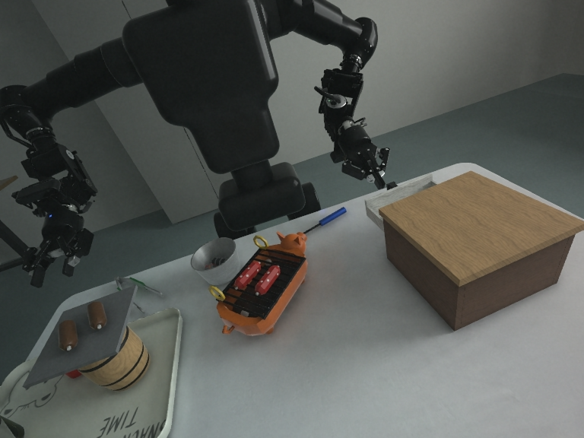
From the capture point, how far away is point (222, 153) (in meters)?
0.786

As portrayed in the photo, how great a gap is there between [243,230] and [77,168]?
482 mm

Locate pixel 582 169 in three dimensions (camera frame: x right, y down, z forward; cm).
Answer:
(174.7, -29.5, 174.4)

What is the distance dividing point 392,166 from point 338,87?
1.705m

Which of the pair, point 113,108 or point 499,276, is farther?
point 113,108

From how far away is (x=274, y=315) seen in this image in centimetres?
51.4

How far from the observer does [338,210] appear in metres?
0.764

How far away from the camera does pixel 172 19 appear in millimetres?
600

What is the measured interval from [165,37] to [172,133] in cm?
161.5

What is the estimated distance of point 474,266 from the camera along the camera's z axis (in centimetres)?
38.7

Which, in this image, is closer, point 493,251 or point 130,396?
point 493,251

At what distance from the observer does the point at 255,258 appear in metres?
0.616

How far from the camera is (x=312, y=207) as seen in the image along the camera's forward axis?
0.954 meters

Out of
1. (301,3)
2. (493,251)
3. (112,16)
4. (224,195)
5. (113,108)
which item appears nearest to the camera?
(493,251)

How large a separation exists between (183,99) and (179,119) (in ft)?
0.159

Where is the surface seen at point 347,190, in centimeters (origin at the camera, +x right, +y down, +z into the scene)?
(43.4, -22.2, 225.1)

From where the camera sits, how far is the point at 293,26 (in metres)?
0.688
